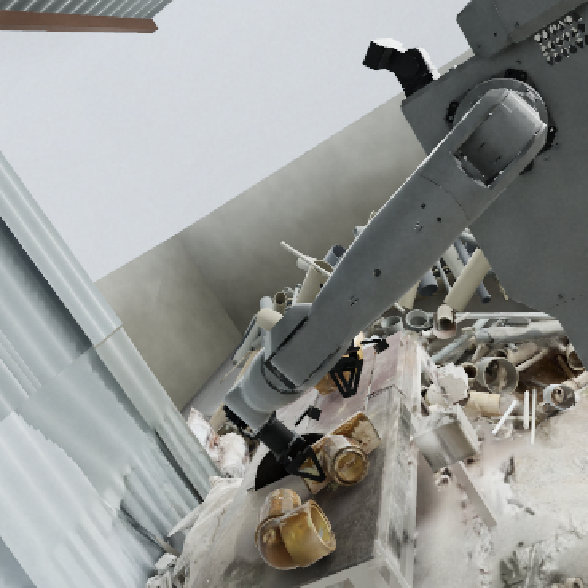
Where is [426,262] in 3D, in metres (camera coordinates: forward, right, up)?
(0.812, 0.188, 0.047)

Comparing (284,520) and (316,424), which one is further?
(316,424)

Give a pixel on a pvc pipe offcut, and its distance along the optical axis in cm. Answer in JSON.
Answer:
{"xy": [505, 373], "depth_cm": 262.2}

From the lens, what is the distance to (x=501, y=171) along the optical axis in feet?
2.736

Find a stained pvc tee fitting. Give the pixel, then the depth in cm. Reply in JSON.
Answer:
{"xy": [346, 466], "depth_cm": 128.2}

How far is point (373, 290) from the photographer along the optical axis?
0.802 meters

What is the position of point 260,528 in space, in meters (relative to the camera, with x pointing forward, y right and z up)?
(1.114, -0.056, -0.424)

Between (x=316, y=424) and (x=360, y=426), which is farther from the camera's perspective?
(x=316, y=424)

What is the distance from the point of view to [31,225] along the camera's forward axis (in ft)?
7.007

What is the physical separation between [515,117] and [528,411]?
1.858m

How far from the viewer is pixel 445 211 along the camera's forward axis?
799mm

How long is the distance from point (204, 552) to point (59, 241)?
1.242m

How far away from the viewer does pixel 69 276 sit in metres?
2.181

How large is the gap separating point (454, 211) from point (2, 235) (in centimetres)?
174.2

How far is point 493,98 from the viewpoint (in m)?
0.808

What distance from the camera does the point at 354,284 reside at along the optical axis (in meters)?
0.804

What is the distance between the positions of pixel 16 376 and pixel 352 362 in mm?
1061

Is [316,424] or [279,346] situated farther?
[316,424]

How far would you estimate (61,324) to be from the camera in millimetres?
2088

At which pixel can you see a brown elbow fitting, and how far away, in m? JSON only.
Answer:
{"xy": [284, 528], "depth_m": 1.051}
